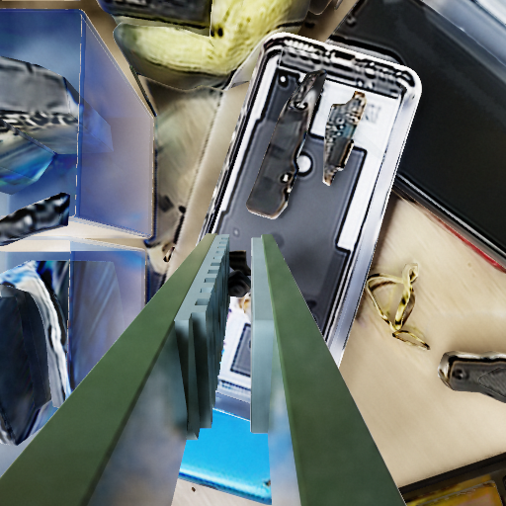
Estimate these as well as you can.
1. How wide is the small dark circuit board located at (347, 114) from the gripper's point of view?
1.4 centimeters
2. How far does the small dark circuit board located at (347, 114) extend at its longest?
4.2 centimeters
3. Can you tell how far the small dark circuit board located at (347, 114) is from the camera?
11.5 centimeters
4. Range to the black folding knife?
12.3 centimeters
